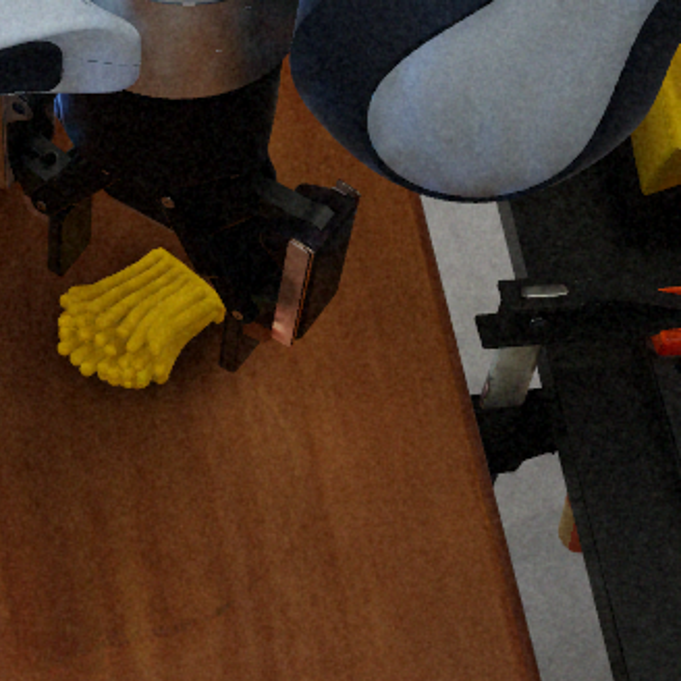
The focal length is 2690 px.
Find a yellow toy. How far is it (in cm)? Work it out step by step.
Position in the image: (129, 318)
Edges: (95, 283), (176, 358)
Size in pixels = √((176 - 95)² + (358 - 283)²) = 110 px
Physical size ≈ 4.3 cm
Depth = focal length × physical size / size in pixels = 2690 × 4.3 / 110 = 105.2 cm
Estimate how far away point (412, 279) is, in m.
1.077
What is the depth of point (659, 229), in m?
1.152
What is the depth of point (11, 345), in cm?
104.6
